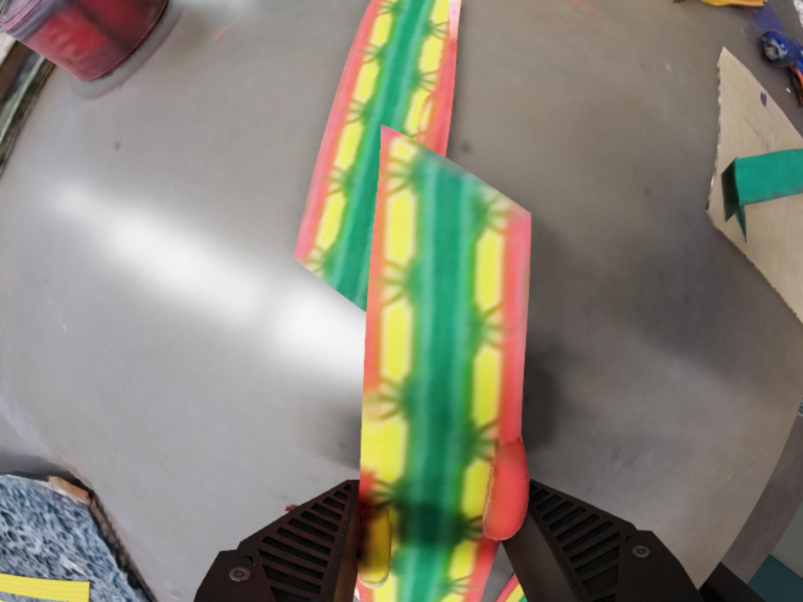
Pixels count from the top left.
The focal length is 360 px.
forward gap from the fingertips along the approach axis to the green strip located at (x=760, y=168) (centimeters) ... 3.6
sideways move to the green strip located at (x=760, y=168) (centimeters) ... 22.4 right
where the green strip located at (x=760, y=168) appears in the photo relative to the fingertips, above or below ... above
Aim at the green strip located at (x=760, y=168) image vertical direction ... up
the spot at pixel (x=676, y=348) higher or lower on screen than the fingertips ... higher
